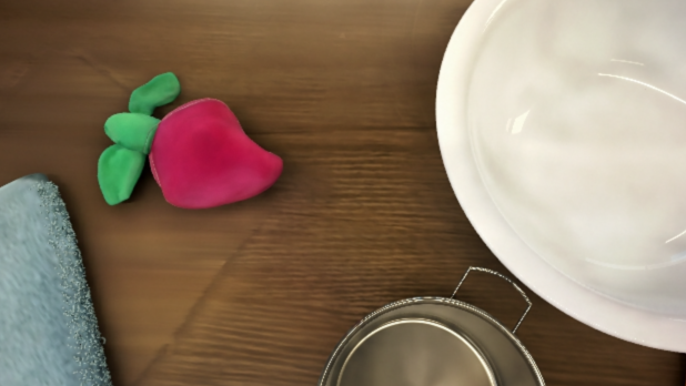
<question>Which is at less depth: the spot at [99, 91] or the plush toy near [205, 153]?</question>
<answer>I'd say the plush toy near [205, 153].</answer>
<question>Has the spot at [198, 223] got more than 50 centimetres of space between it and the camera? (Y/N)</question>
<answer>N</answer>
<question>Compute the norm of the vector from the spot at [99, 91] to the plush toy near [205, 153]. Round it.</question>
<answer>Roughly 11 centimetres in a straight line.</answer>
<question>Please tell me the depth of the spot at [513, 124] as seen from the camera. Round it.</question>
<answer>It's 31 centimetres away.</answer>
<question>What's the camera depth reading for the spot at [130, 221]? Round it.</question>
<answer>Close to 30 centimetres.</answer>
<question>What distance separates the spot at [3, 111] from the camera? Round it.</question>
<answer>Depth: 33 centimetres.</answer>
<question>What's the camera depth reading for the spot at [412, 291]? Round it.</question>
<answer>29 centimetres or so.</answer>
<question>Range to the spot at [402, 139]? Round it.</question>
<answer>The camera is 31 centimetres from the spot at [402, 139].</answer>
